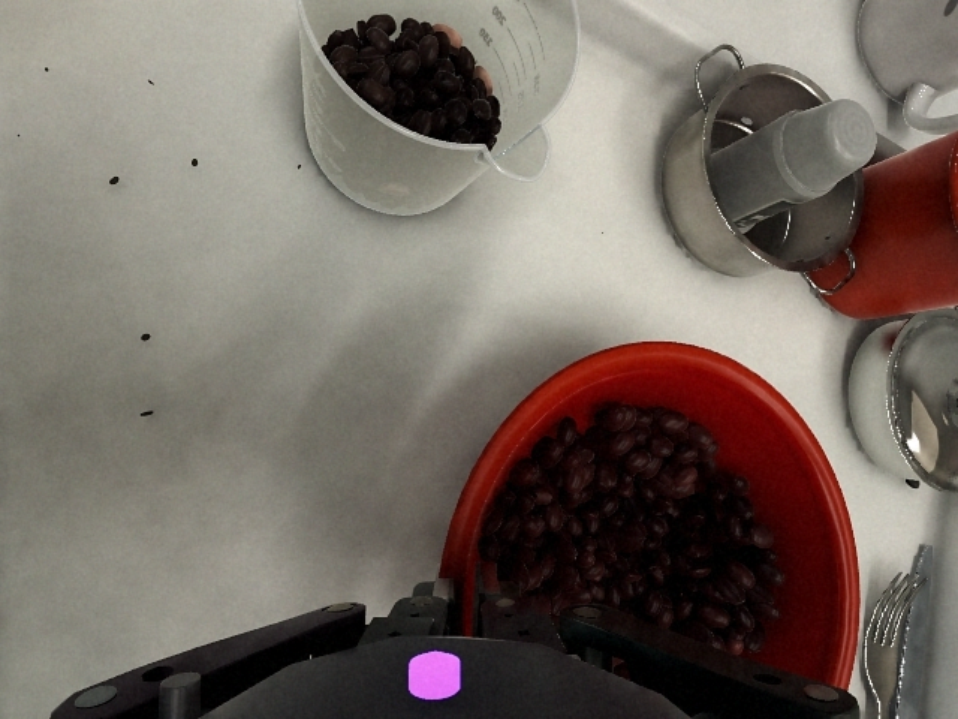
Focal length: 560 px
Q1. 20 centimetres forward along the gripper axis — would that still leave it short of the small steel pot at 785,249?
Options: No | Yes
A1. No

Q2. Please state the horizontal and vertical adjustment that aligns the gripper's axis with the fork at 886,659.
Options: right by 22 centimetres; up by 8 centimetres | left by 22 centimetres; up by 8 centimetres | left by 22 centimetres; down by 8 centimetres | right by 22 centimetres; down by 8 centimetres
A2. right by 22 centimetres; down by 8 centimetres

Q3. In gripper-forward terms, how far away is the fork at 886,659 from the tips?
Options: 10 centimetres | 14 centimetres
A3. 14 centimetres

